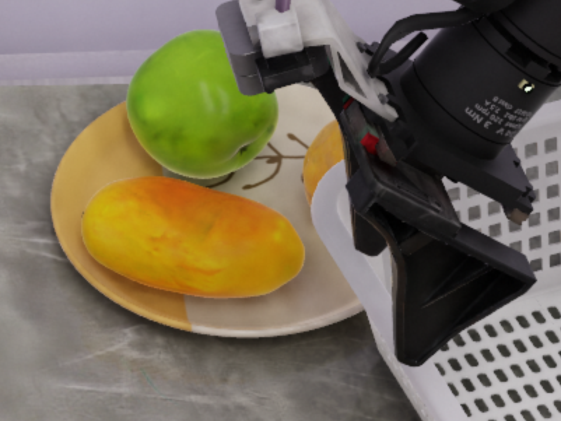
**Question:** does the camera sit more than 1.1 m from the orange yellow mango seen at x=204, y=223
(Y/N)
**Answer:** Y.

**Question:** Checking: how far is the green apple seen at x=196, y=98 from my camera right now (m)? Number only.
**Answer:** 1.74

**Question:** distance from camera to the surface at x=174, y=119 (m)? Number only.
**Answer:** 1.75

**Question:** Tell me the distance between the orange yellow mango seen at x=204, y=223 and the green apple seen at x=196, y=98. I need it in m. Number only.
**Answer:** 0.08

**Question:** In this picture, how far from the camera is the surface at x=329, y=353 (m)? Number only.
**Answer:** 1.71

